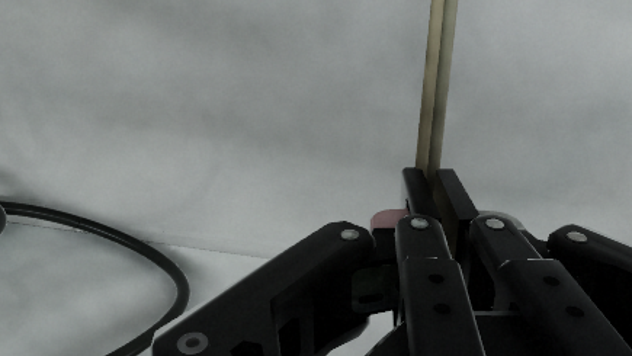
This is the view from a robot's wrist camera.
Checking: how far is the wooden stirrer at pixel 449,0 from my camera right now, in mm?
139 millimeters.
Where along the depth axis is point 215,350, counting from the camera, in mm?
87 millimeters.
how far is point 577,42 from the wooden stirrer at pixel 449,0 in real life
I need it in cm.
12.2 centimeters.
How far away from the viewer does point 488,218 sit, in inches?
5.1 inches.
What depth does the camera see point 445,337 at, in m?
0.084 meters.
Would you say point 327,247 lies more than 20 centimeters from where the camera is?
No.
